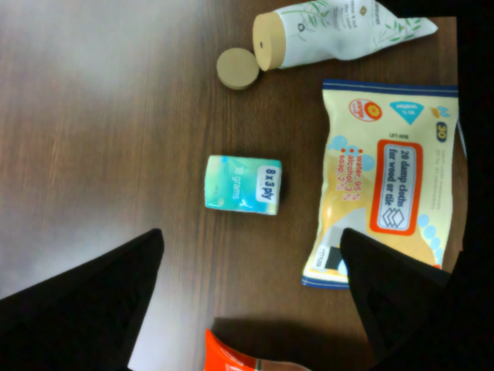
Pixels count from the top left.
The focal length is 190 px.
**Question:** How much left-right adjustment before the fingers are lined up with the tissue pack at <242, 182>? In centimeters, please. Answer in a sentence.
**Answer:** Centering the tool tip on the tissue pack at <242, 182> calls for a sideways translation of 0.7 cm to the left.

**Question:** What tool-frame translation puts the tip on the white squeeze tube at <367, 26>? In centimeters, please. Answer in a sentence.
**Answer:** The move that takes the tool tip to the white squeeze tube, in its own frame, is 12.5 cm to the right, 13.1 cm up and 17.5 cm forward.

**Question:** Fingertips to the surface at <390, 24>: how far? In centimeters, please. Answer in a sentence.
**Answer:** Distance from the claw tips to the surface at <390, 24> is estimated at 26.8 cm.

**Question:** Along the tool's pointing axis, how far past the tip is the tissue pack at <242, 182>? In centimeters, please. Answer in a sentence.
**Answer:** Projected onto the approach axis, the distance from the fingertips to the tissue pack at <242, 182> comes to 8.7 cm.

**Question:** Hey, is the hand aimed at the surface at <325, 261> to within about 4.9 cm? Write 1 for yes and 0 for no.
**Answer:** 0

**Question:** How much left-right adjustment before the fingers are lined up with the surface at <52, 169>? In centimeters, please. Answer in a sentence.
**Answer:** The TCP must translate sideways to align with the surface at <52, 169>, by 22.5 cm to the left.

**Question:** Robot, how far forward along the gripper's pointing direction is the surface at <52, 169> from your fingertips? In centimeters, please. Answer in a sentence.
**Answer:** Measured along the approach axis, the fingertips are short of the surface at <52, 169> by 12.1 cm.

